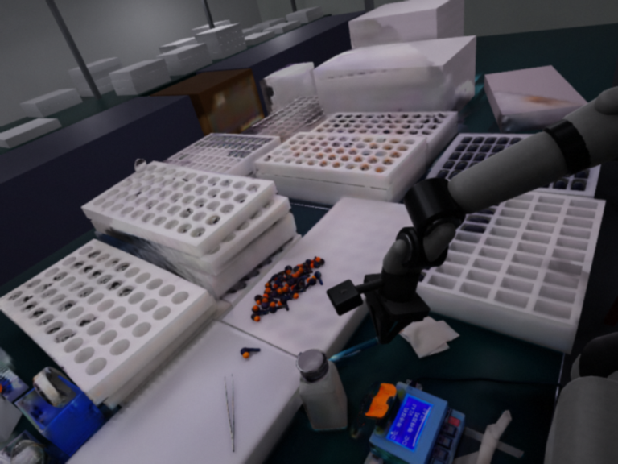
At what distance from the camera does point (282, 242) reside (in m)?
0.94

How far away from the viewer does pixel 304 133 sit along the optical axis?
54.40 inches

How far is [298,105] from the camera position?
6.074 feet

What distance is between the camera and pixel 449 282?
0.74 meters

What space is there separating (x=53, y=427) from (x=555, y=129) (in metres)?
0.83

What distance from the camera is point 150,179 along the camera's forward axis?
1117mm

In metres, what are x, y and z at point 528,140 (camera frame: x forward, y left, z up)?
(0.453, -0.255, 0.106)

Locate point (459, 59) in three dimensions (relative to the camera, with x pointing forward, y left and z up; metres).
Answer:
(1.425, -0.552, 0.632)

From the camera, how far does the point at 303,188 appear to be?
1.19m

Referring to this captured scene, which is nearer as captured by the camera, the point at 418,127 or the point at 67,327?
the point at 67,327

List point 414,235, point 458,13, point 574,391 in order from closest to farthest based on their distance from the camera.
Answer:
point 574,391 → point 414,235 → point 458,13

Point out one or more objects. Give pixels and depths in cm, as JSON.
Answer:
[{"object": "blue pen", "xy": [336, 359], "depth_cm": 63.4}, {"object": "blue tester", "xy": [410, 425], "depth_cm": 54.4}]

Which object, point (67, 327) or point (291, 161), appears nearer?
point (67, 327)

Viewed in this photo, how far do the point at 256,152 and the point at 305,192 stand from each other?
0.28 meters

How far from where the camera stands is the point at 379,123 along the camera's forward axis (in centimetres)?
140.9

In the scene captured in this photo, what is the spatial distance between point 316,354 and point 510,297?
0.36m

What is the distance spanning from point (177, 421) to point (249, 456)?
0.14m

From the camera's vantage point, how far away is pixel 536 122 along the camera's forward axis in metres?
1.27
